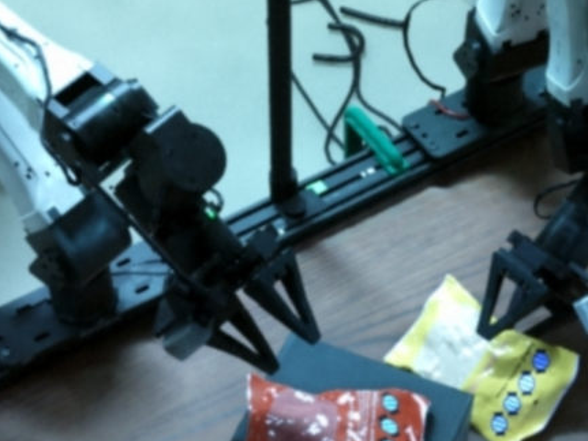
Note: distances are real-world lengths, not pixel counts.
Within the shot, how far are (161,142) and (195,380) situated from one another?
0.398 m

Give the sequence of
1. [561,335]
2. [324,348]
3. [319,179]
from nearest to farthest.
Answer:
[324,348] < [561,335] < [319,179]

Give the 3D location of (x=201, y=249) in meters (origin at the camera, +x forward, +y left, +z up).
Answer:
(1.432, 0.076, -0.024)

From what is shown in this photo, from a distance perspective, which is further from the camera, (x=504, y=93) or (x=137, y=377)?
(x=504, y=93)

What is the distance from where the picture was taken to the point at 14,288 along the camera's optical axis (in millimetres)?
2715

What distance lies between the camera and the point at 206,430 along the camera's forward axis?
5.447 feet

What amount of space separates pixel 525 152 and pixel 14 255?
1.129 meters

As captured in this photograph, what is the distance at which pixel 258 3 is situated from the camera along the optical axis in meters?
3.115

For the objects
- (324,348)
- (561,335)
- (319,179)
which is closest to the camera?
(324,348)

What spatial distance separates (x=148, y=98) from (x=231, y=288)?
178 mm

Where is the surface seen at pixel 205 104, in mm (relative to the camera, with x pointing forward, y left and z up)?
(2958, 151, 198)

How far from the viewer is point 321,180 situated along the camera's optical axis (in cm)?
184.0

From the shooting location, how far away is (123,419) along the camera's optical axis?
1671mm

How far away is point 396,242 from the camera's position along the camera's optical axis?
1801 mm

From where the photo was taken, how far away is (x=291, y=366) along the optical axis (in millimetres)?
1604

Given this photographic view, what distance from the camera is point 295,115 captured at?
2.936 m

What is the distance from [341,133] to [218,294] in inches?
60.84

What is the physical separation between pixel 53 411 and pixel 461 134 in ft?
1.719

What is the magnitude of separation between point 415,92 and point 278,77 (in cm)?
132.0

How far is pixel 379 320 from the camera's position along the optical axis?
173.8 centimetres

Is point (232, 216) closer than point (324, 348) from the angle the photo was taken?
No

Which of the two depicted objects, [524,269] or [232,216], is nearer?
[524,269]

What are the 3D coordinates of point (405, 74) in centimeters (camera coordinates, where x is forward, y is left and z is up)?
(299.1, -19.3, 25.2)
